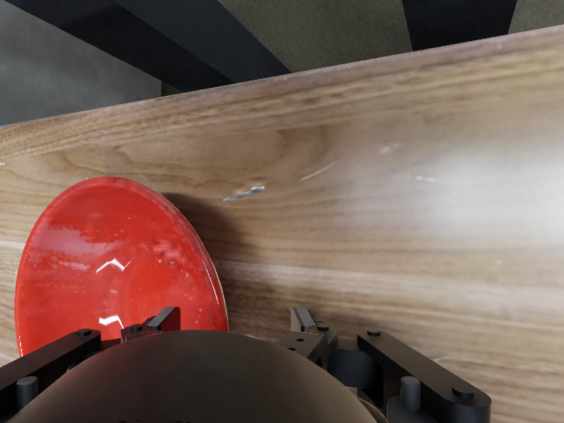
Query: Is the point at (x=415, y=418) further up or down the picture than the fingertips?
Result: Down
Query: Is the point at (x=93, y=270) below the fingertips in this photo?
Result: No
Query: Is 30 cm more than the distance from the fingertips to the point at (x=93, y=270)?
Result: Yes
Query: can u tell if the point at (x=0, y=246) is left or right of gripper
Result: Left
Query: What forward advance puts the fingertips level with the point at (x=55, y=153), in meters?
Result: 0.12 m
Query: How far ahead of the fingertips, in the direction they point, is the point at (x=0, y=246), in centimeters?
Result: 16 cm
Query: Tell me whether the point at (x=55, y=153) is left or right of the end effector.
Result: Left
